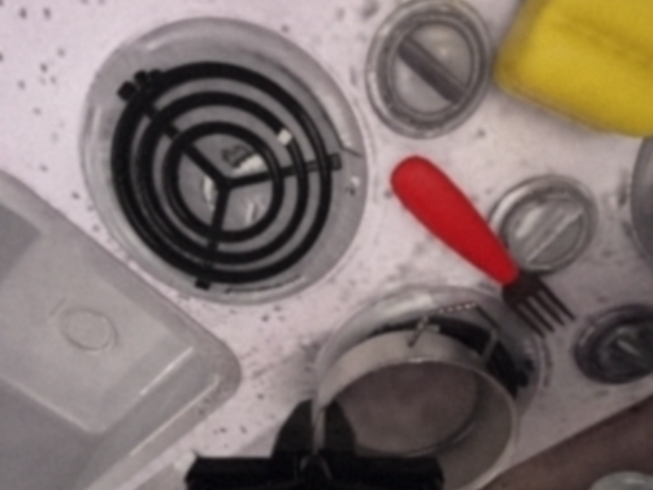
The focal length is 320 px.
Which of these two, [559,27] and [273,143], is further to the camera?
[273,143]

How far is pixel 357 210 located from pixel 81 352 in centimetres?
27.6

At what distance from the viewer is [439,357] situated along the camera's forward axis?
0.143 meters

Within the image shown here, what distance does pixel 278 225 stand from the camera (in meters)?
0.166

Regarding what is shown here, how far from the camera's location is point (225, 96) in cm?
13.7

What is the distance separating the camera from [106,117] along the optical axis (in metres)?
0.145

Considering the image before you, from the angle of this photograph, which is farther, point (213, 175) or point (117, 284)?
point (117, 284)

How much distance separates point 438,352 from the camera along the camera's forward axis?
0.146 metres

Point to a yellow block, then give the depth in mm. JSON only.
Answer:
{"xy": [614, 30], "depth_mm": 107}

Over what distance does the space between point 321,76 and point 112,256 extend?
14.0 centimetres

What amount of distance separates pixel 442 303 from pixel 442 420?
71 millimetres

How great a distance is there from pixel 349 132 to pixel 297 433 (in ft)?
0.433

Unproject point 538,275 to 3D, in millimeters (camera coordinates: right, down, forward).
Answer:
(112, 16, 170)

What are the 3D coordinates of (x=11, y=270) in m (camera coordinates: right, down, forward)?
(-0.238, 0.019, 0.246)

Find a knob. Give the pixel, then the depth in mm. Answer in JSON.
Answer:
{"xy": [607, 338], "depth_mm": 179}

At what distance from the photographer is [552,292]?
6.69 inches

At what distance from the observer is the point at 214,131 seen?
142mm

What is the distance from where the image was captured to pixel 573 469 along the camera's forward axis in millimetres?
202

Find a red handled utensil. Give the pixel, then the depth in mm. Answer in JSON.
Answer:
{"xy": [444, 199], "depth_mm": 149}

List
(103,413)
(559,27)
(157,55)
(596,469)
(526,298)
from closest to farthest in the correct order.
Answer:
(559,27) < (157,55) < (526,298) < (596,469) < (103,413)
